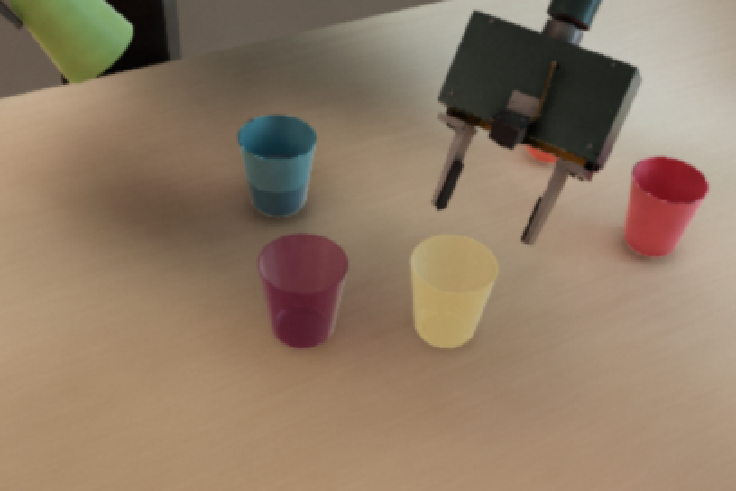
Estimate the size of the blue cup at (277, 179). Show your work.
True span ≈ 10.2 cm
Edges: (277, 115), (277, 216)
Span in the image = 216 - 115 = 101 px
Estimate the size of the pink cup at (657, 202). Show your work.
True span ≈ 10.2 cm
Edges: (631, 247), (682, 160)
Span in the image = √((682 - 631)² + (247 - 160)²) = 101 px
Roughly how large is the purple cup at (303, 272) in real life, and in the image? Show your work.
True span ≈ 10.2 cm
Edges: (303, 232), (303, 347)
Span in the image = 347 - 232 = 115 px
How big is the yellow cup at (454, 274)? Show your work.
True span ≈ 10.2 cm
Edges: (454, 235), (454, 347)
Span in the image = 347 - 235 = 112 px
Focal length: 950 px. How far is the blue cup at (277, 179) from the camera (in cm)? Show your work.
Distance = focal length · true span / span in the image = 950 · 10.2 / 101 = 95.9 cm
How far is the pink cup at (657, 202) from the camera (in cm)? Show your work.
Distance = focal length · true span / span in the image = 950 · 10.2 / 101 = 95.9 cm
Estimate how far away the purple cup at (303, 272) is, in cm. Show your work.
Distance = focal length · true span / span in the image = 950 · 10.2 / 115 = 84.3 cm
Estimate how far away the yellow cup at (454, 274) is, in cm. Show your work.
Distance = focal length · true span / span in the image = 950 · 10.2 / 112 = 86.5 cm
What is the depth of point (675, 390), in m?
0.865
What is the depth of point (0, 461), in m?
0.746
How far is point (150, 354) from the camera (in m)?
0.836
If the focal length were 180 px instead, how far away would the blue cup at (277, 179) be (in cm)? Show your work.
Distance = focal length · true span / span in the image = 180 · 10.2 / 101 = 18.2 cm
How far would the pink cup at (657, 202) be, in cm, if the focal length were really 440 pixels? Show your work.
Distance = focal length · true span / span in the image = 440 · 10.2 / 101 = 44.4 cm
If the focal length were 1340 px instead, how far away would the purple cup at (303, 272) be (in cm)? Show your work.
Distance = focal length · true span / span in the image = 1340 · 10.2 / 115 = 118.9 cm
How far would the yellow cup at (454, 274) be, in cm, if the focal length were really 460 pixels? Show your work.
Distance = focal length · true span / span in the image = 460 · 10.2 / 112 = 41.9 cm
